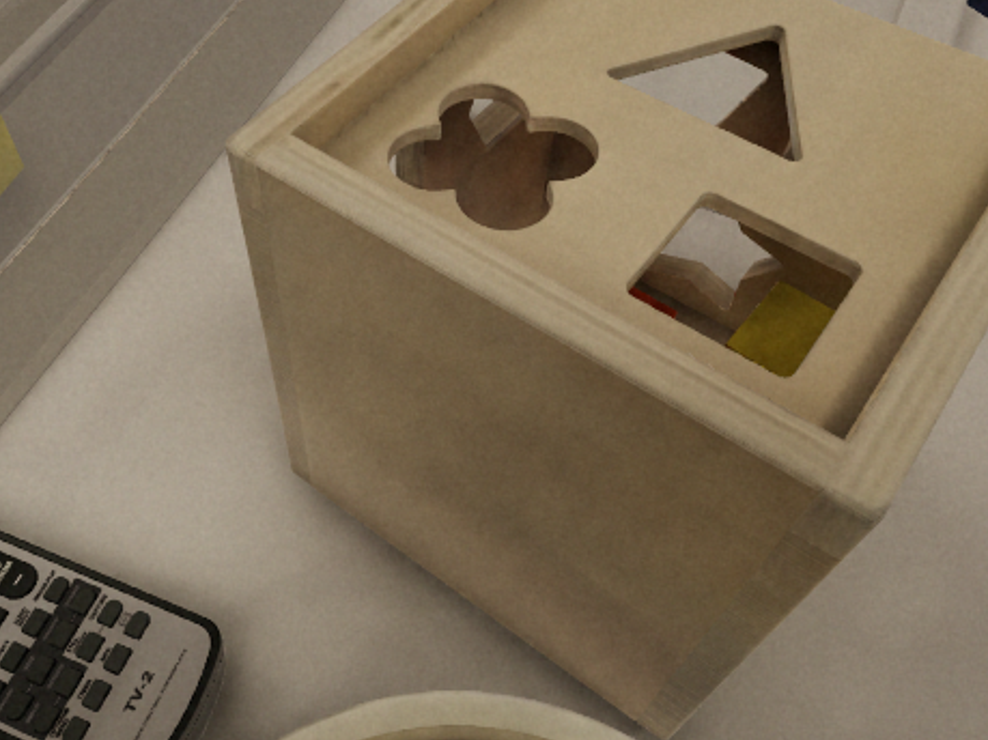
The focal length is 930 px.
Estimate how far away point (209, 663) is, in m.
0.253
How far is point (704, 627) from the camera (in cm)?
20.1
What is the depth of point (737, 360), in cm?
17.4
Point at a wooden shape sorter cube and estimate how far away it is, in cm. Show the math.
Location: (418, 306)
Endpoints: (375, 21), (933, 425)
Size in the image = √((933 − 375)² + (425 − 21)²) = 689 px
Actual size ≈ 14.0 cm
Depth = focal length × actual size / size in the image = 930 × 14.0 / 689 = 18.9 cm
